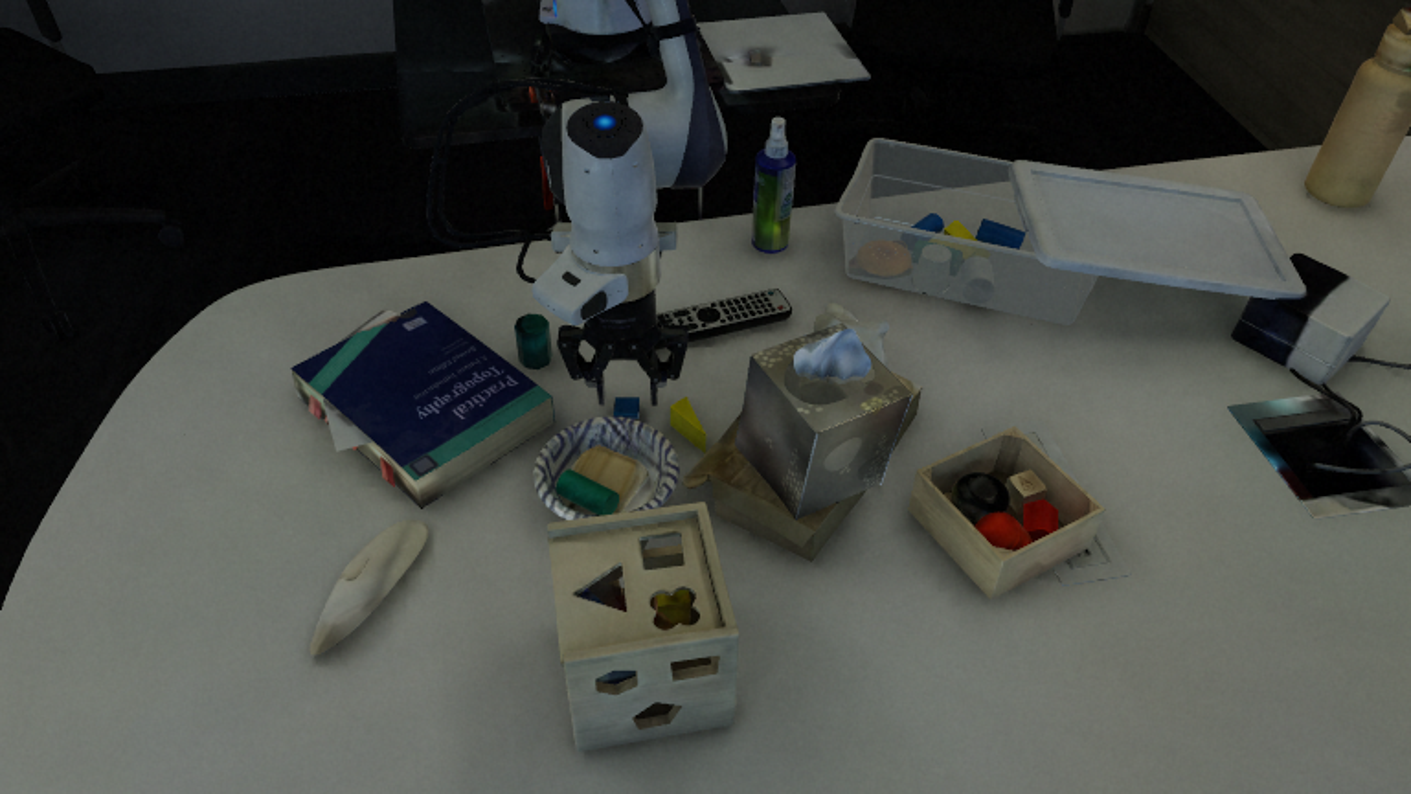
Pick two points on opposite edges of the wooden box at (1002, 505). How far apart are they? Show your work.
Actual span ~ 14.6 cm
Edges: (955, 454), (1056, 564)
Span in pixels = sqrt((1056 - 955)**2 + (564 - 454)**2) = 149 px
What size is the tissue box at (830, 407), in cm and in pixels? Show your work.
Actual span ~ 16.7 cm
Edges: (755, 469), (883, 365)
Span in pixels = sqrt((883 - 755)**2 + (469 - 365)**2) = 165 px
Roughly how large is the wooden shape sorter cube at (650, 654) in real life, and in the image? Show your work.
Actual span ~ 19.7 cm
Edges: (630, 511), (662, 736)
Span in pixels = sqrt((662 - 630)**2 + (736 - 511)**2) = 227 px
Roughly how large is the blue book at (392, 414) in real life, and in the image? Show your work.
Actual span ~ 21.1 cm
Edges: (337, 451), (491, 349)
Span in pixels = sqrt((491 - 337)**2 + (451 - 349)**2) = 185 px
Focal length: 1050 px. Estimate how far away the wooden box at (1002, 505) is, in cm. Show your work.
Distance from the camera = focal length * actual span / span in pixels = 1050 * 14.6 / 149 = 102.9 cm
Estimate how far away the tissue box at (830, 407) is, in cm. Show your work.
Distance from the camera = focal length * actual span / span in pixels = 1050 * 16.7 / 165 = 106.3 cm
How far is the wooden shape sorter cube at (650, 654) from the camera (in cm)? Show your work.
Distance from the camera = focal length * actual span / span in pixels = 1050 * 19.7 / 227 = 91.1 cm
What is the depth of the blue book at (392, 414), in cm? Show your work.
Distance from the camera = focal length * actual span / span in pixels = 1050 * 21.1 / 185 = 119.8 cm
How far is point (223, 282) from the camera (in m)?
2.583
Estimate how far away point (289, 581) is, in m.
1.035
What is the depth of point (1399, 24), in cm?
138.7
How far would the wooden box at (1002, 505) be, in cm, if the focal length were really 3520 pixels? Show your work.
Distance from the camera = focal length * actual span / span in pixels = 3520 * 14.6 / 149 = 344.9 cm
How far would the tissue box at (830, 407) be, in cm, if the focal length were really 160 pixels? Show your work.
Distance from the camera = focal length * actual span / span in pixels = 160 * 16.7 / 165 = 16.2 cm
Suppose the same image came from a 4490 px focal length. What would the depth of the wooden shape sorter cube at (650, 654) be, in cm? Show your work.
Distance from the camera = focal length * actual span / span in pixels = 4490 * 19.7 / 227 = 389.7 cm
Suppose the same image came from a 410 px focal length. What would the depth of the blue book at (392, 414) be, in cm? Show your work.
Distance from the camera = focal length * actual span / span in pixels = 410 * 21.1 / 185 = 46.8 cm
